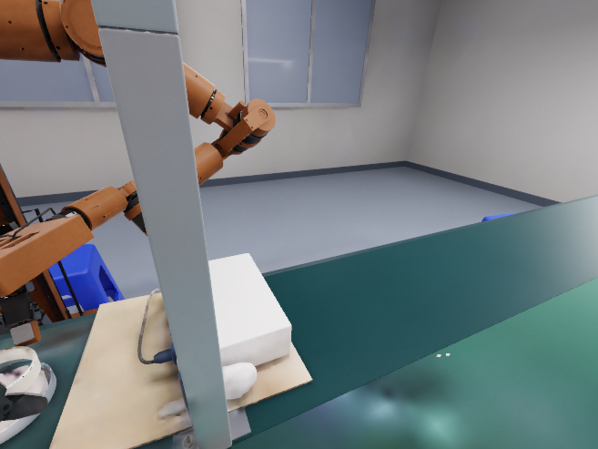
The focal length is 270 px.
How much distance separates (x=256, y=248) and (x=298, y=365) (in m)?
1.79

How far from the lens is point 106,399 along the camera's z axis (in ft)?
1.16

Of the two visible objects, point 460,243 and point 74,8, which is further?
point 460,243

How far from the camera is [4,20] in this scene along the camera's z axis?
1.368 feet

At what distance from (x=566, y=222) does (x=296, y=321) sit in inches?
43.63

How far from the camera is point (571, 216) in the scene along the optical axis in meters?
1.09

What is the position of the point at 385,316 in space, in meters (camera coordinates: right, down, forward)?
(0.170, 0.186, 0.543)

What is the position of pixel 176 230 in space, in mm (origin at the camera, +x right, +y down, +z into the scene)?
(-87, 5, 181)

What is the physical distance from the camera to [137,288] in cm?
164.8

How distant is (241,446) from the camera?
0.32 metres

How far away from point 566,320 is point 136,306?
86.7 cm

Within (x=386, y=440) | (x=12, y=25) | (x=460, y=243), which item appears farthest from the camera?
(x=460, y=243)

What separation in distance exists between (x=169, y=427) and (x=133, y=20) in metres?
0.43

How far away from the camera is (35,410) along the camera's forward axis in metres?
0.26

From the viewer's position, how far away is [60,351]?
1.369ft

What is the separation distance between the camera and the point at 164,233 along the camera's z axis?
0.18 meters

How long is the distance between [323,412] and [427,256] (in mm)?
537

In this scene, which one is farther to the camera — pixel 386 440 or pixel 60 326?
pixel 60 326

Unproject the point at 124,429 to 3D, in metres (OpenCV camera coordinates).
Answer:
(-0.227, 0.265, 0.321)

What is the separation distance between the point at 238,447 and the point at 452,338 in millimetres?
406

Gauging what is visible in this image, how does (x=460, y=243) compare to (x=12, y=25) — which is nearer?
(x=12, y=25)

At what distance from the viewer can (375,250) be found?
781mm

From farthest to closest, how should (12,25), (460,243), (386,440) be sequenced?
1. (460,243)
2. (12,25)
3. (386,440)
